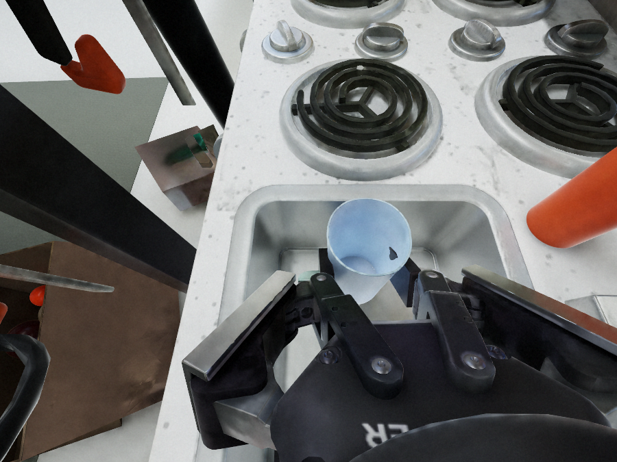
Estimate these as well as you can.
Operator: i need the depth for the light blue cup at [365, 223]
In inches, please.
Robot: Roughly 6.5 inches
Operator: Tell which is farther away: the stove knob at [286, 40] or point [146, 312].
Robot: Point [146, 312]
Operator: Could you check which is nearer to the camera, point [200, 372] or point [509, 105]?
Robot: Point [200, 372]
